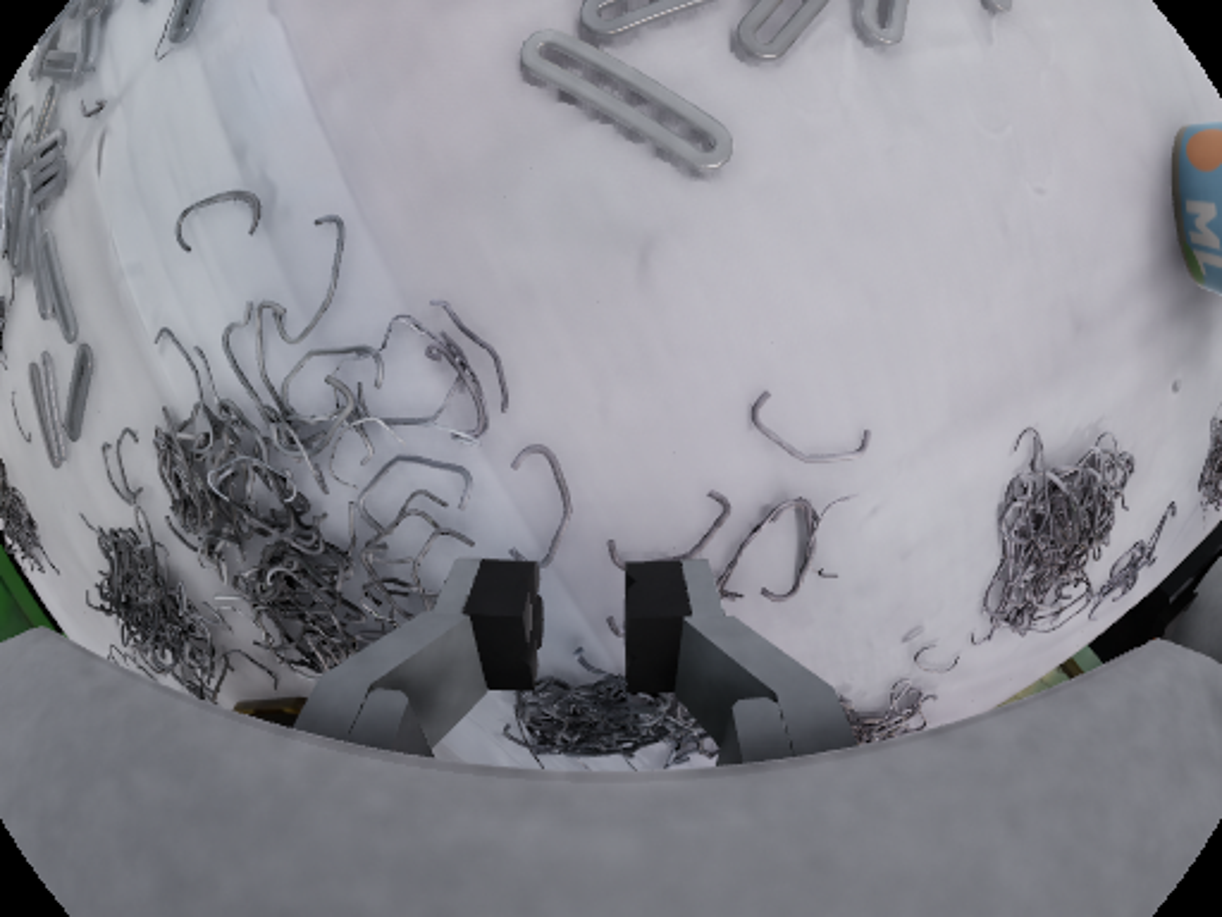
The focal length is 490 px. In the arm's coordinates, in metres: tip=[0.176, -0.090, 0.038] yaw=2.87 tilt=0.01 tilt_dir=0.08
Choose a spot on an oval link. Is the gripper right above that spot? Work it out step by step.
Oval link: pixel (605, 106)
Going straight down, the gripper lands at: (595, 465)
Error right in the image ~ 0.004 m
Error up in the image ~ 0.095 m
Image right, in the arm's axes = (cos(yaw), sin(yaw)) = (cos(2.87), sin(2.87)) = (-0.963, 0.268)
Image up, in the arm's axes = (-sin(yaw), cos(yaw)) = (-0.268, -0.963)
Move = error right * image right + error up * image up = 0.004 * (-0.963, 0.268) + 0.095 * (-0.268, -0.963) = (-0.029, -0.090) m
Target = tip + move = (0.176, -0.090) + (-0.029, -0.090) = (0.147, -0.180) m
Length of the move = sqrt((-0.029)**2 + (-0.090)**2) = 0.095 m
Lined up (within 0.02 m)? 0.095 >= 0.02, so no
